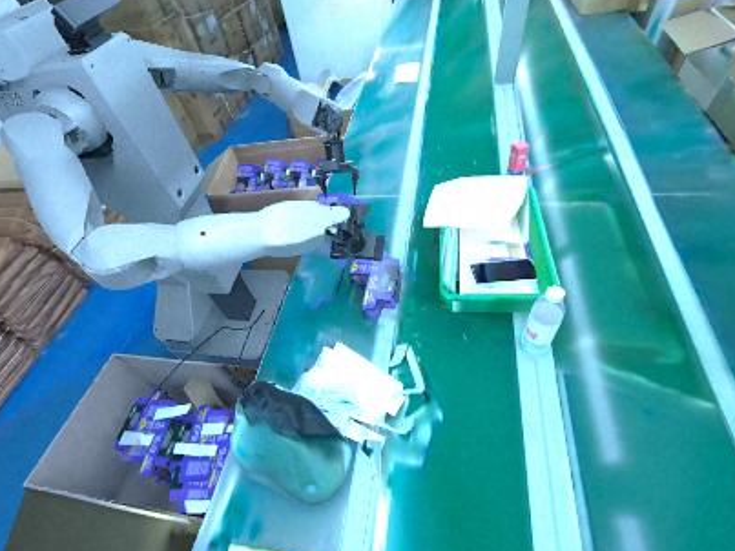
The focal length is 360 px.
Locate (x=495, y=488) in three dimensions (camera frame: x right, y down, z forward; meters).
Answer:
(0.247, 0.416, 0.714)

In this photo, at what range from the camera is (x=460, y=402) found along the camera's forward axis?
826 mm

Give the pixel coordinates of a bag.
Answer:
[281, 446]

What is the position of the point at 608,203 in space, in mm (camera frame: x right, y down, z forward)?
(737, -221, 1164)

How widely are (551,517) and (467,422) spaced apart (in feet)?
0.68

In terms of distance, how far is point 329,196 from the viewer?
121.2 centimetres

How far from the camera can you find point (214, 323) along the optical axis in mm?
1630

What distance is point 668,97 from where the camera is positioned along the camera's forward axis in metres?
1.47

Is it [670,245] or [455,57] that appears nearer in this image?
[670,245]

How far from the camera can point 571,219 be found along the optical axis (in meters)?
1.14

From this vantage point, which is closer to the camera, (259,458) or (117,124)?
(259,458)

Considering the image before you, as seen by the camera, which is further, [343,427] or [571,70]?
[571,70]

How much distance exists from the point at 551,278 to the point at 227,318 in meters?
1.37

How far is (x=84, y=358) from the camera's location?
76.24 inches

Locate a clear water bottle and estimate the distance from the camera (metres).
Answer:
(553,300), 0.723 metres

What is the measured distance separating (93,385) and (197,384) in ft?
0.99

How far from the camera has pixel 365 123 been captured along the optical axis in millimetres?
1669

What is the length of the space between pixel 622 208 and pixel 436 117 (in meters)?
0.84

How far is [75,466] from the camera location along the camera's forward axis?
1010mm

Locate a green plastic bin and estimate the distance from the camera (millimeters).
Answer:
(455, 263), 980 millimeters
